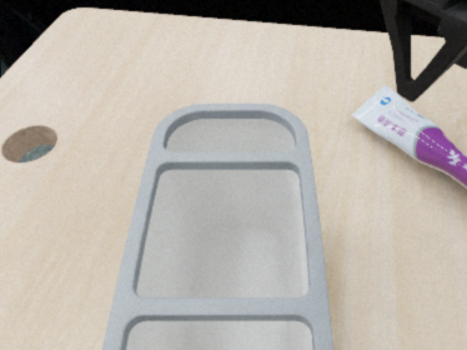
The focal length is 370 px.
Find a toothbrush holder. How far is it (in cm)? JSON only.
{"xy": [217, 295], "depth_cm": 25.1}
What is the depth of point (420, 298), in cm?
25.2
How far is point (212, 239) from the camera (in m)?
0.277
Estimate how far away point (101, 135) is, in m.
0.346
